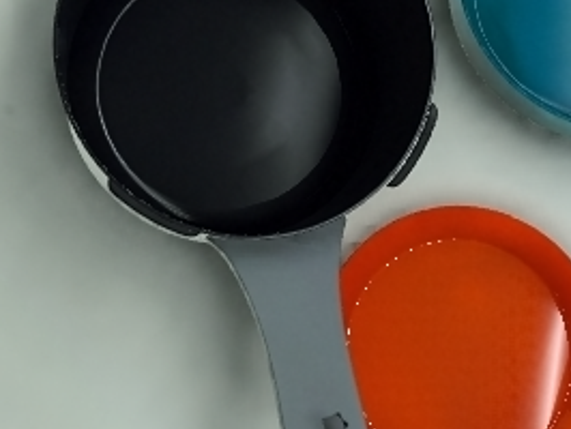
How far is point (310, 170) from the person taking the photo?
54.2 centimetres

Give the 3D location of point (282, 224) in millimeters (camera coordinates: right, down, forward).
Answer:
(-1, 3, 534)

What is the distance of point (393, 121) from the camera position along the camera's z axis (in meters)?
0.51

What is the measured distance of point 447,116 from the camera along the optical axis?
1.811 ft

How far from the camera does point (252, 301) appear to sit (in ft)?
1.54

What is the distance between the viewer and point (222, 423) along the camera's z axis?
531mm

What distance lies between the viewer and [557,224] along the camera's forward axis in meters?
0.55

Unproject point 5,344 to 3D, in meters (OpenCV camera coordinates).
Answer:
(-0.093, 0.043, 0.530)

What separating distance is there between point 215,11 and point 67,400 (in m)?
0.14

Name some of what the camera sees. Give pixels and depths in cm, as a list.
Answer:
- small red plate [469, 363]: 53.9 cm
- black pot [230, 108]: 53.8 cm

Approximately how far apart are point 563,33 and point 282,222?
12.2 cm

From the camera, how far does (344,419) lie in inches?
18.57

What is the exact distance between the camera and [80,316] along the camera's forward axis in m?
0.53

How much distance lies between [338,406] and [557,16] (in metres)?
0.17
